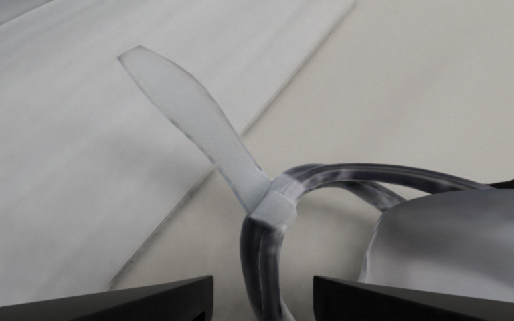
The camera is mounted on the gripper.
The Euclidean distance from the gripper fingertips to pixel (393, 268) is 0.056 metres.
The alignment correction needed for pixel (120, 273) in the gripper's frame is 0.106 metres left and 0.032 metres down.
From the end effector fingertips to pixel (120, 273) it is 0.140 metres.
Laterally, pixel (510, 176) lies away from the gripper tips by 0.197 metres right.
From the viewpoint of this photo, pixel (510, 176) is 0.187 metres away.
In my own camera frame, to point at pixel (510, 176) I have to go up.
